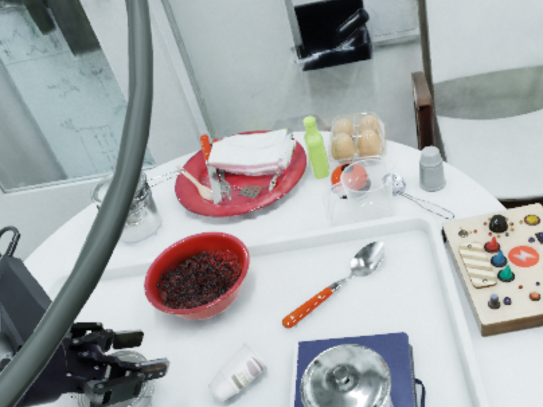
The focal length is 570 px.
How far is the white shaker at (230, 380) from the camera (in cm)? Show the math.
Physical size ≈ 7.4 cm
Edges: (215, 396), (258, 353)
Size in pixels = √((258 - 215)² + (396 - 353)²) = 61 px
Depth = focal length · physical size / size in pixels = 570 · 7.4 / 61 = 69.1 cm
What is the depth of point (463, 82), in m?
1.853
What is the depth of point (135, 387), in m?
0.621
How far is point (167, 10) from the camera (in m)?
1.700
